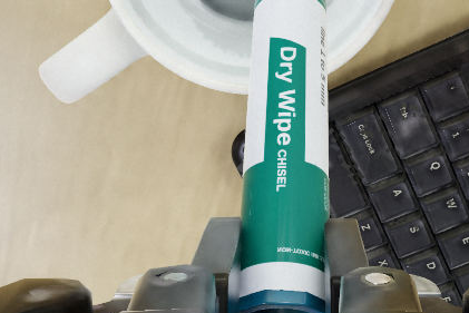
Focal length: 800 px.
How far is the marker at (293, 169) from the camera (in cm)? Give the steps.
True size ≈ 1.8 cm
Edge pixels: (242, 169), (328, 170)
Size in the image = √((328 − 242)² + (170 − 169)²) = 86 px
Distance = focal length × true size ÷ size in the image = 800 × 1.8 ÷ 86 = 16.7 cm
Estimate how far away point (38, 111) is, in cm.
34.9
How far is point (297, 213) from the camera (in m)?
0.16
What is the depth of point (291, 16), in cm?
18.3
